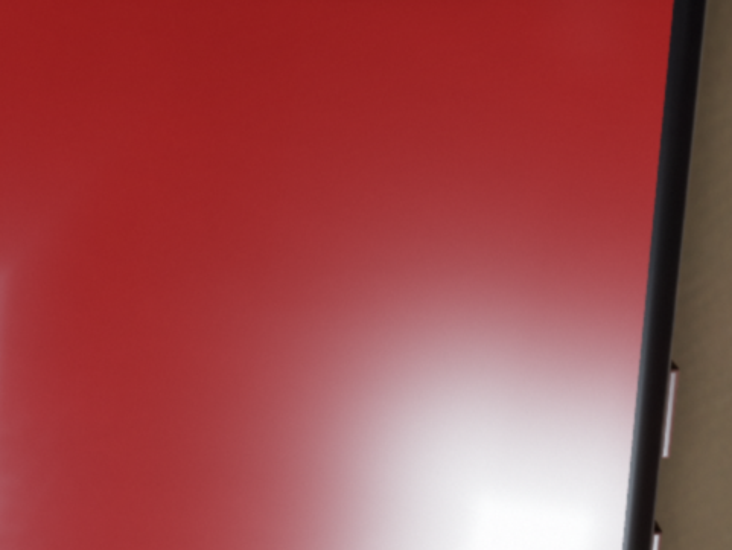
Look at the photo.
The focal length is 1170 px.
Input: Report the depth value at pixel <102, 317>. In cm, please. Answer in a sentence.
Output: Pixel <102, 317> appears at a camera distance of 12.1 centimetres.
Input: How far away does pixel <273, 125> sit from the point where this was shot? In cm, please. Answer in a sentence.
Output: The distance between the lens and pixel <273, 125> is 11.6 centimetres.
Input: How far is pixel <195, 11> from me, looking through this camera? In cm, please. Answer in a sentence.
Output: In this image, the depth of pixel <195, 11> is roughly 11.2 centimetres.
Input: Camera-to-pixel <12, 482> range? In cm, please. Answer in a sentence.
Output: The camera sees pixel <12, 482> at a depth of 12.7 centimetres.
